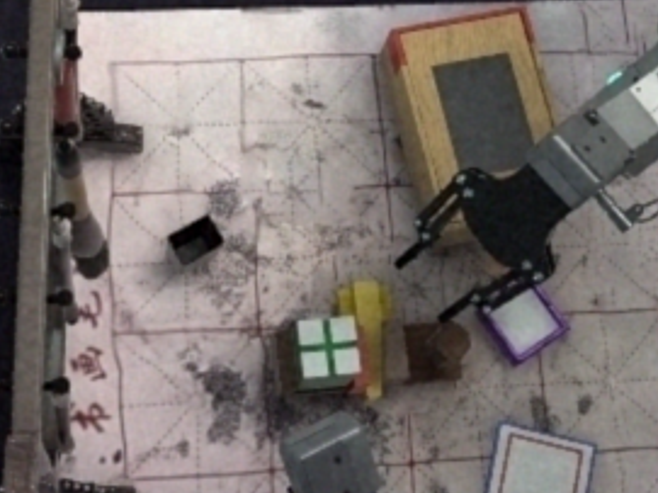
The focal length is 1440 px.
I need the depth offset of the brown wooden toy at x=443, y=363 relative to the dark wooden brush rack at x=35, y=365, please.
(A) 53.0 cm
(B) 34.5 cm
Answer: B
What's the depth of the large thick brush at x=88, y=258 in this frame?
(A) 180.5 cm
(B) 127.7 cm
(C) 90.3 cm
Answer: C
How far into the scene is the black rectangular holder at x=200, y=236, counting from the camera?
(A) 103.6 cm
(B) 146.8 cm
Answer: A
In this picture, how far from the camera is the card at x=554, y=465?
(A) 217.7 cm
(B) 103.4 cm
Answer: B
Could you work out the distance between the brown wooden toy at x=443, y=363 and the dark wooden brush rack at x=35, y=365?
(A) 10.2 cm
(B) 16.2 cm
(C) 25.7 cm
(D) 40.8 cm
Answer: D
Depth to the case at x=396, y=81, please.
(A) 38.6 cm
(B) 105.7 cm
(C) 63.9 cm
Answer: B
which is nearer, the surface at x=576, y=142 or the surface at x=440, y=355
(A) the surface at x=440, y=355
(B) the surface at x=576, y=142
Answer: B
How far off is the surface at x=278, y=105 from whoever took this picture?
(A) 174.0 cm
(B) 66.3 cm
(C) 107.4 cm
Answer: C
